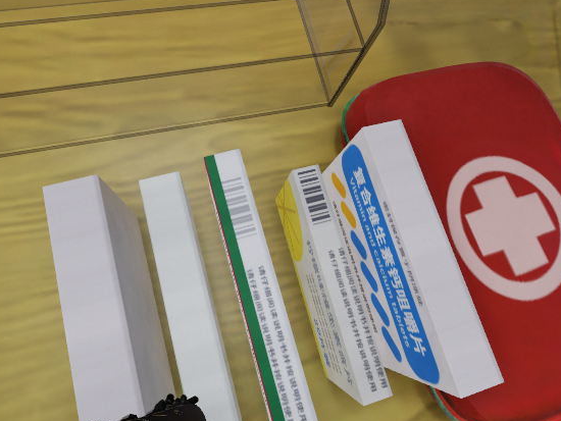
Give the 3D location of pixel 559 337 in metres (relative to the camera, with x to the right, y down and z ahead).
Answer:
(0.141, 0.064, 0.206)

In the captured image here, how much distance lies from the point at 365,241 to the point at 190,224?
96 mm

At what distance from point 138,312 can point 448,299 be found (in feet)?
0.435

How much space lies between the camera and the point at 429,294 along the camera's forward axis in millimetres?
168

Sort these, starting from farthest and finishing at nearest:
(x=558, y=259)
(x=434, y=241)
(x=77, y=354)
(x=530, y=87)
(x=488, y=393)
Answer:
(x=530, y=87), (x=558, y=259), (x=488, y=393), (x=434, y=241), (x=77, y=354)

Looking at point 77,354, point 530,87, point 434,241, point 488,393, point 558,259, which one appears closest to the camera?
point 77,354

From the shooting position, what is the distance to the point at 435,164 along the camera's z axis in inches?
8.49

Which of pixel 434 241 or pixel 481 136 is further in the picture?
pixel 481 136

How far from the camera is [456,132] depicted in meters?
0.223

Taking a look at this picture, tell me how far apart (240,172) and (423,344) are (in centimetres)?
11.2

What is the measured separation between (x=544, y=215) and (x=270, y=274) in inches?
6.44

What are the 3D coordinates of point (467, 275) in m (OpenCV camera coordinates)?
(0.096, 0.033, 0.205)

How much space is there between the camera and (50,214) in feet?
0.476

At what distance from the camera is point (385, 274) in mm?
197

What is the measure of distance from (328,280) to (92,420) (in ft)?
0.345

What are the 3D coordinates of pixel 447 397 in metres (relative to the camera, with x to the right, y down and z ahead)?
(0.084, 0.094, 0.207)

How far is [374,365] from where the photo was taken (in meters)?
0.174

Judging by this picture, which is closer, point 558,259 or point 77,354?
point 77,354

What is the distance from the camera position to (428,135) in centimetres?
21.9

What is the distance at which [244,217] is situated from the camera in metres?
0.167

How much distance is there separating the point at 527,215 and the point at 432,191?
56mm

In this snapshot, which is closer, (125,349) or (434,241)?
(125,349)

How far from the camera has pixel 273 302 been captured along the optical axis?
161mm
